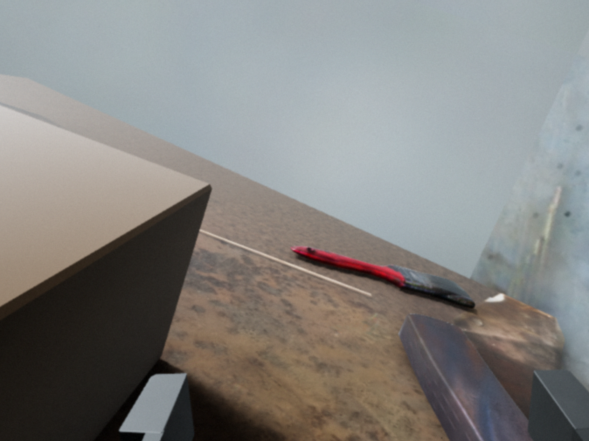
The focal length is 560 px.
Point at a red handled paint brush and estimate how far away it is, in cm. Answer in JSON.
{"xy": [433, 284], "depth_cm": 64.4}
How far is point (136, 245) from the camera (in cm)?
21.6
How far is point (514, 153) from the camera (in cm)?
76.5
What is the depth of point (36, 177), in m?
0.225
